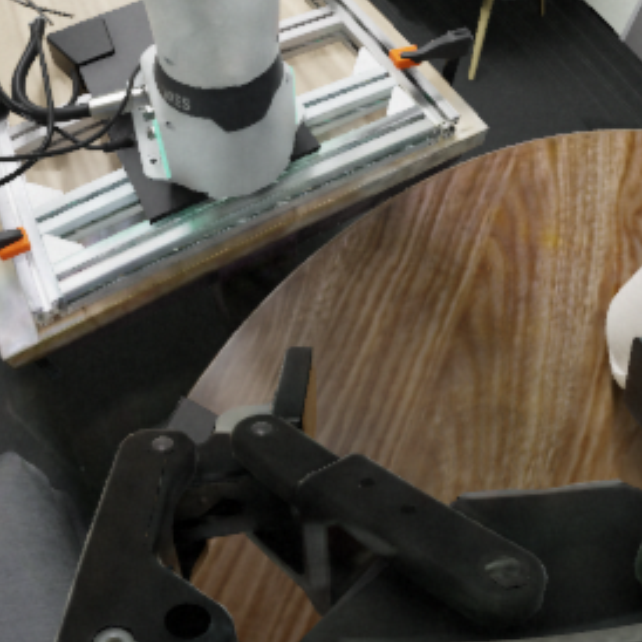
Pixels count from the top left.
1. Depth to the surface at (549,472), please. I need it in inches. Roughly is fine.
12
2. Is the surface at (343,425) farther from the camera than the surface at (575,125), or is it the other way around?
surface at (575,125)
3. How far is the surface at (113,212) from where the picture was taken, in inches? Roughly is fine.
25
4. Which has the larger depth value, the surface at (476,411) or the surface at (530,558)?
surface at (476,411)
